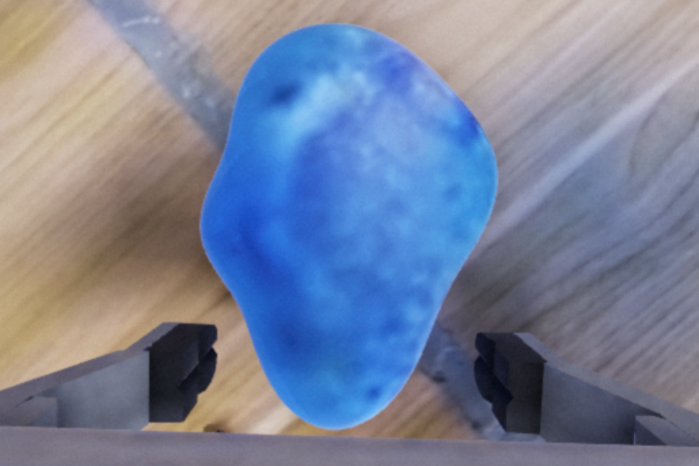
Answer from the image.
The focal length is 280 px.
Is the spot at (185,106) inside 49 millimeters of the manipulator's finger tips? Write 1 for yes and 0 for no.
0

Is the spot at (593,0) inside 300 millimeters of the manipulator's finger tips? Write 1 for yes and 0 for no.
1

